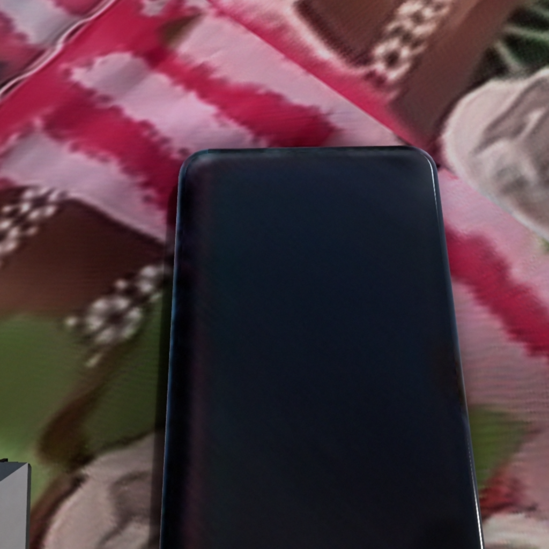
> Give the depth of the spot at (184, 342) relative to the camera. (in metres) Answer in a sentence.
The z-distance from the camera to the spot at (184, 342) is 0.094 m.
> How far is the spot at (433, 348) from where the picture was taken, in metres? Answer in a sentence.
The distance between the lens and the spot at (433, 348) is 0.093 m.
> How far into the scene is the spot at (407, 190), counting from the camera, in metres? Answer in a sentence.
The estimated depth of the spot at (407, 190) from the camera is 0.103 m.
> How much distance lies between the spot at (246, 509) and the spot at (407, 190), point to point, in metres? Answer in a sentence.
As the crow flies, the spot at (246, 509) to the spot at (407, 190) is 0.094 m.
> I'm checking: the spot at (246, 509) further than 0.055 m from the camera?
yes
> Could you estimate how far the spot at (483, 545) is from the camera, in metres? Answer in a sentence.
Measured from the camera, the spot at (483, 545) is 0.083 m away.
